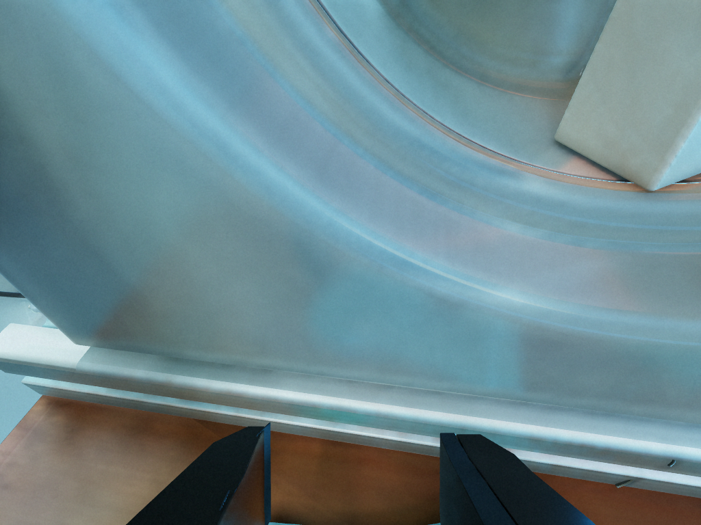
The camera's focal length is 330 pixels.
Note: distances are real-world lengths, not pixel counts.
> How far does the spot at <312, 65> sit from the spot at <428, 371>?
~90 mm
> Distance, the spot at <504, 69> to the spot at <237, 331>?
~163 mm
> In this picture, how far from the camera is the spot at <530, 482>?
~62 mm
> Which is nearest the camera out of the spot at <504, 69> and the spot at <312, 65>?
the spot at <312, 65>
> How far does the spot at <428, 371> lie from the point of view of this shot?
~103 mm
